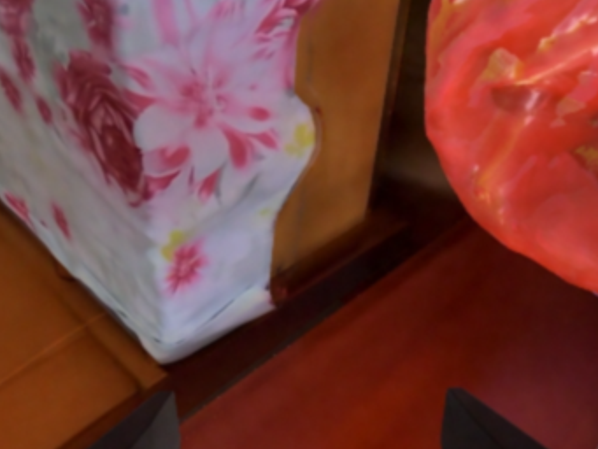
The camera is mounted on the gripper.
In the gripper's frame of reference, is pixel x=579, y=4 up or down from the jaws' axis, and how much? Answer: 5.7 cm up
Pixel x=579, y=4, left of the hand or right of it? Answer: Right
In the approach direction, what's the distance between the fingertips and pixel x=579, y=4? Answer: 34.1 cm
